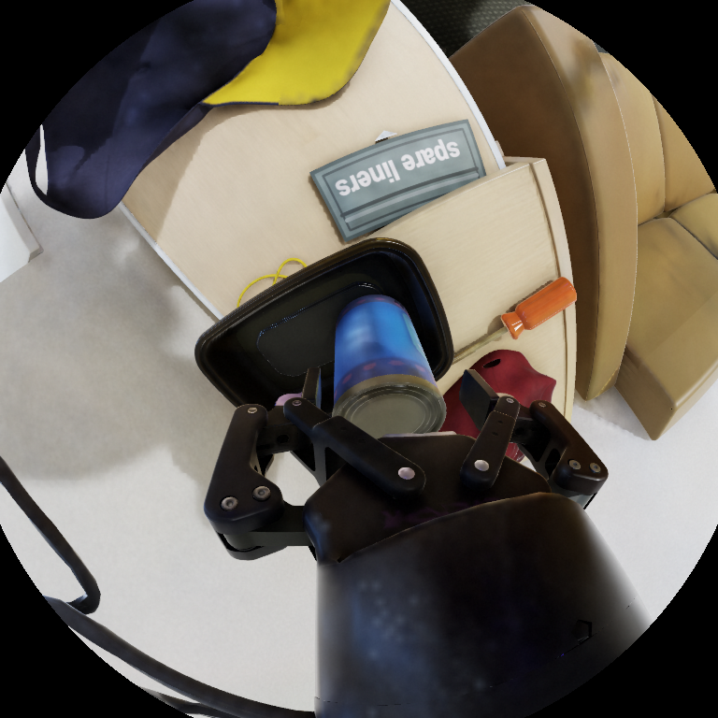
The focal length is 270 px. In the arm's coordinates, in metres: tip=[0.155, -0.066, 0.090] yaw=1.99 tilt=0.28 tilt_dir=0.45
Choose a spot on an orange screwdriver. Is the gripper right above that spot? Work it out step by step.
Orange screwdriver: pixel (546, 299)
Where the gripper would land: (376, 304)
Offset right in the picture ≈ 0.166 m
Offset up in the picture ≈ 0.031 m
Picture right, in the arm's axes = (cos(yaw), sin(yaw)) = (cos(1.99), sin(1.99)) = (-0.407, 0.913)
Picture up, in the arm's axes = (-sin(yaw), cos(yaw)) = (-0.913, -0.407)
Move = offset right × picture right + offset up × picture up = 0.166 × (-0.407, 0.913) + 0.031 × (-0.913, -0.407) = (-0.096, 0.139) m
Target = tip + move = (0.155, -0.066) + (-0.096, 0.139) = (0.059, 0.073) m
Length of the move = √((-0.096)² + 0.139²) = 0.169 m
Lined up (within 0.02 m)? 0.169 ≥ 0.02, so no
